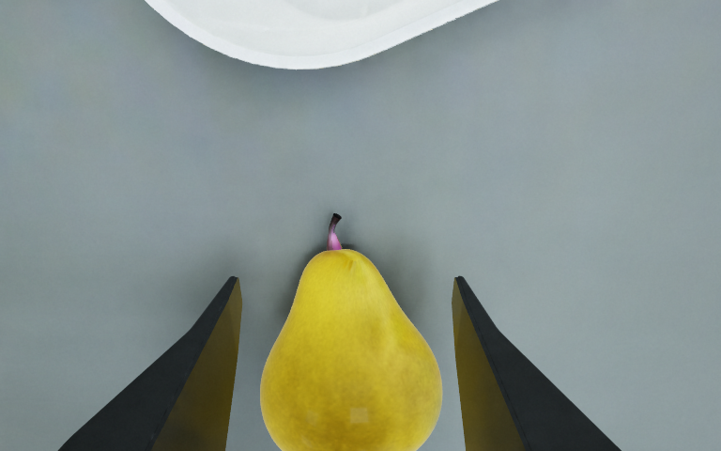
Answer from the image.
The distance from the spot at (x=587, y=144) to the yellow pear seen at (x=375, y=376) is 130 millimetres.
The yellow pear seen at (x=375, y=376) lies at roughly 166 millimetres from the camera.
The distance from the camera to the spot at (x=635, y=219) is 205 millimetres.
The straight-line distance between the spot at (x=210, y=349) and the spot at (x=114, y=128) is 115 millimetres.
